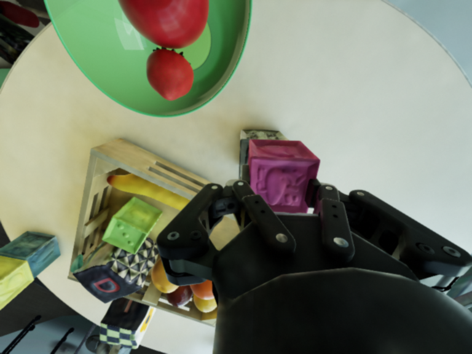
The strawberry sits fifteen centimetres from the gripper's fingertips.
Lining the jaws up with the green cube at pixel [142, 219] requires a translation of nineteen centimetres left and eleven centimetres down.
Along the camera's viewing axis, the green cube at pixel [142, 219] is twenty-seven centimetres out.
